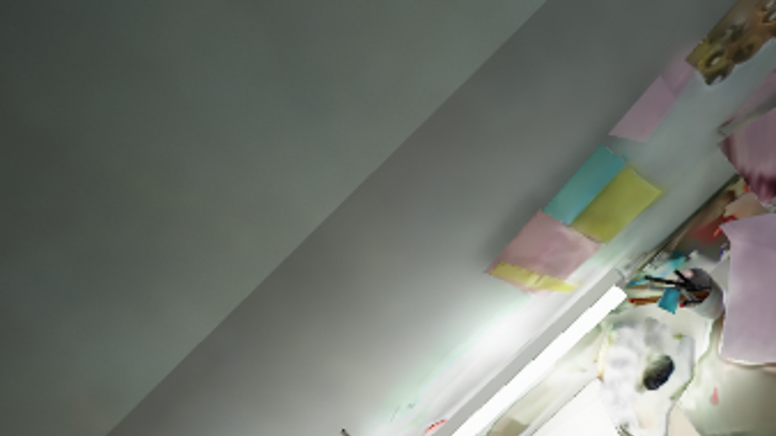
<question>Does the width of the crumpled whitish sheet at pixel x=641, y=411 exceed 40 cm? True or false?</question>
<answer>False</answer>
